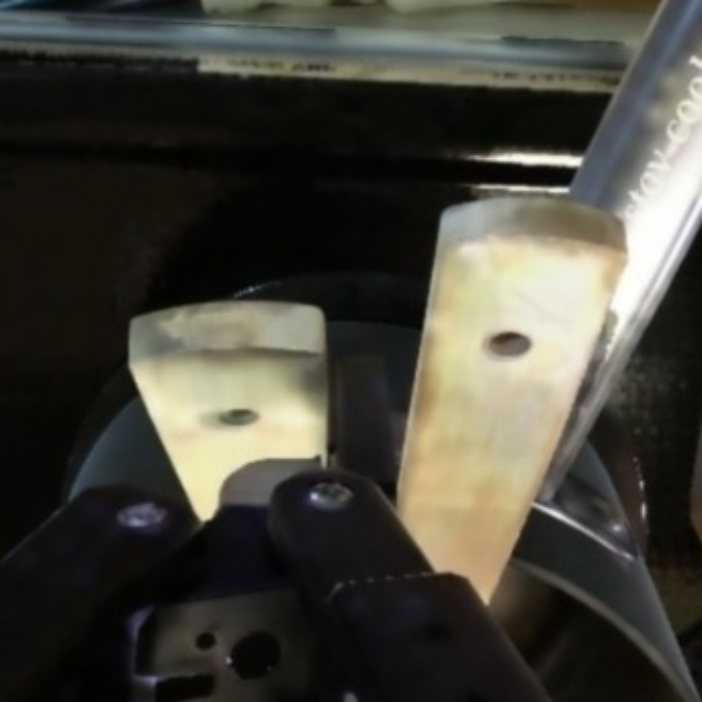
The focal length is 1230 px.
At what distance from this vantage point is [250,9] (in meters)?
0.405

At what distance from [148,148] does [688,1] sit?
0.169 meters

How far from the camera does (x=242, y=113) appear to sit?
0.338 metres

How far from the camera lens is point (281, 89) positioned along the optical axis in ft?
1.103

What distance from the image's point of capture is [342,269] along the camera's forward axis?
36.4cm

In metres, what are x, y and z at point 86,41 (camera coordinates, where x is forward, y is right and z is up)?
(0.366, -0.080, 0.094)

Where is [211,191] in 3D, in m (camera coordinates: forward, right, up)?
(0.353, -0.040, 0.046)

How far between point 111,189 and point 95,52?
0.132ft

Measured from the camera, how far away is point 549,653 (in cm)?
40.0

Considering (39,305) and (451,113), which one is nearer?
(451,113)

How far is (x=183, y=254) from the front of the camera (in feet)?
1.186

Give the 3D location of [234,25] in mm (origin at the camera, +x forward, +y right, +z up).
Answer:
(367, -35, 98)

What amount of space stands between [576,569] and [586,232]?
0.120 metres

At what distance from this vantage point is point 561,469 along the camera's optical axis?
270mm

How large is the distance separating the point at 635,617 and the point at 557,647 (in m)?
0.138

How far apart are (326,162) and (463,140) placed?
0.127 feet

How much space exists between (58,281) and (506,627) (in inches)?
6.94

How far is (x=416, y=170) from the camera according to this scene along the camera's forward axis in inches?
13.73

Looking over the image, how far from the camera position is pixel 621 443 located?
0.386 m
